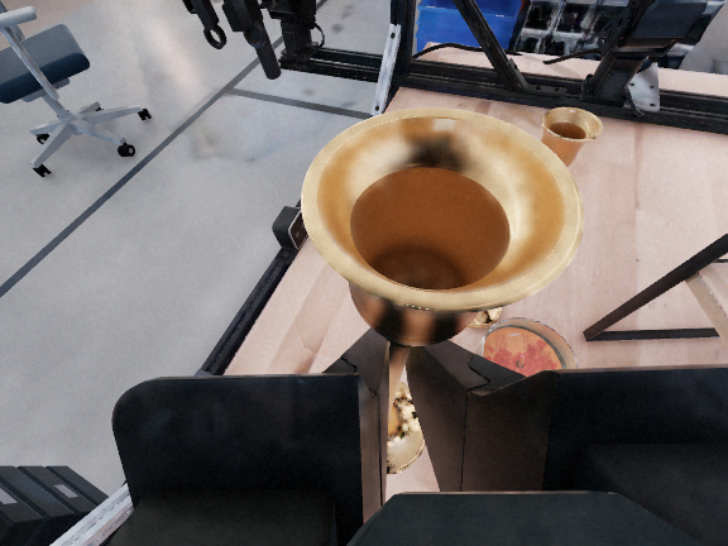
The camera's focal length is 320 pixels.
> Quick one: depth of the gold candle stick holder located at column 400, row 226? Give it in metres. Digits only.
0.061
> Quick one: depth of the orange candle located at column 542, row 329? Give it in metres. Digits only.
0.293
> Quick one: depth of pixel column 296, row 269? Give it in metres. Digits only.
0.433
